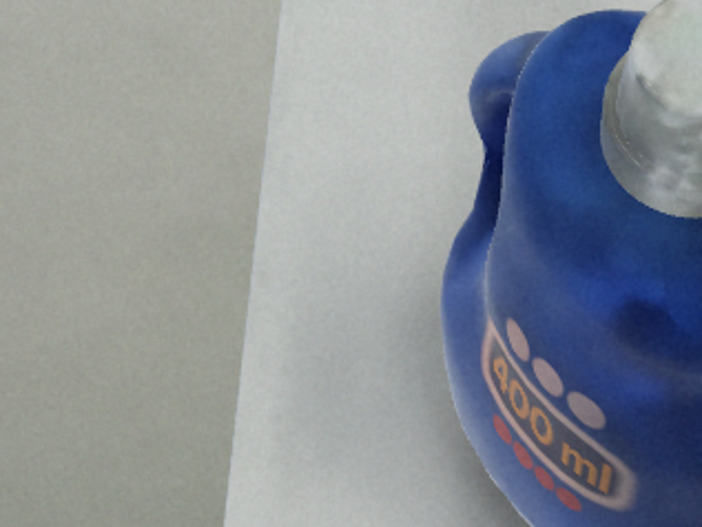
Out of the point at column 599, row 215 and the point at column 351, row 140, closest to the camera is the point at column 599, row 215.
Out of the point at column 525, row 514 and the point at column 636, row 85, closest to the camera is the point at column 636, row 85.
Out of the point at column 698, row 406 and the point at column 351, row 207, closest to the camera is the point at column 698, row 406.
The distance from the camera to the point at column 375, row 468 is 0.61m.
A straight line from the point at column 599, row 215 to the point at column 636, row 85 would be 0.03m long.
